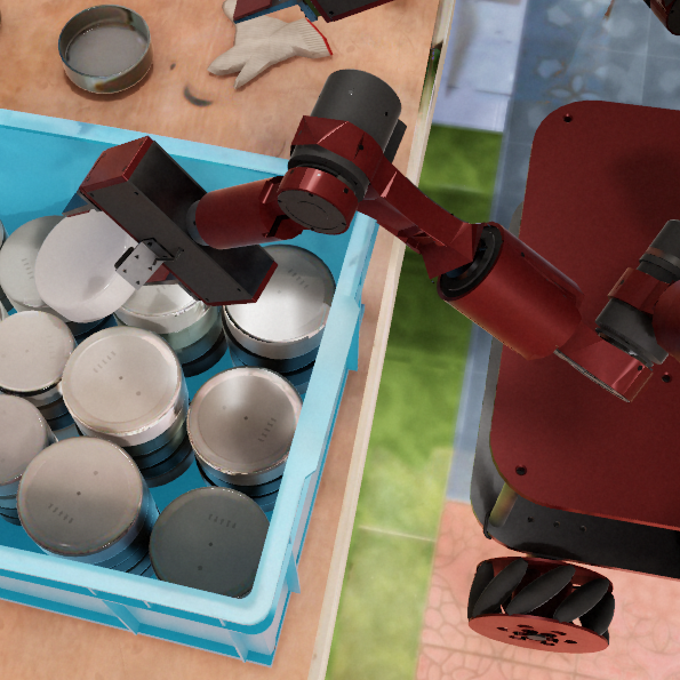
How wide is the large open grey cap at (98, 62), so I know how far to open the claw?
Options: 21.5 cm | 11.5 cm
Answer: 11.5 cm
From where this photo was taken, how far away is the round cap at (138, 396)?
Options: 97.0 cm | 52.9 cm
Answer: 97.0 cm
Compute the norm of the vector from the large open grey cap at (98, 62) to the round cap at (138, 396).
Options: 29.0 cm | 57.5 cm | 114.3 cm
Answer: 57.5 cm
